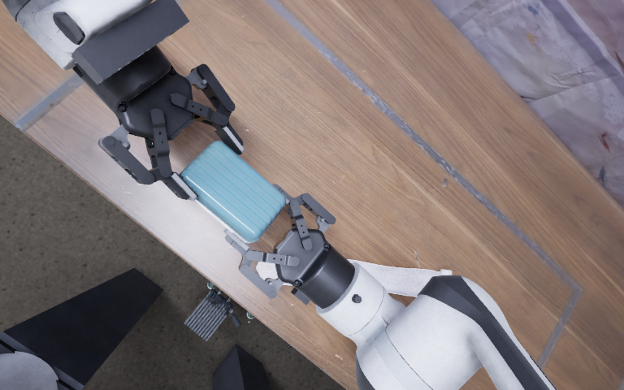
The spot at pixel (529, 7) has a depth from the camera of 631 mm.
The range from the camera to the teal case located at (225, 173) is 402 mm.
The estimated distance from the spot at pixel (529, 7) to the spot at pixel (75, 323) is 1034 mm.
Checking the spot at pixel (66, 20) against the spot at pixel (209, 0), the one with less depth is the spot at pixel (66, 20).
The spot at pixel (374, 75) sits 707 mm from the camera.
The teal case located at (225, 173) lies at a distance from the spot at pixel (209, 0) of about 408 mm.
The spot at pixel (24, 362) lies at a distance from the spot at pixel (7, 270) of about 994 mm.
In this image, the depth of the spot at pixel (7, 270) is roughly 1221 mm.
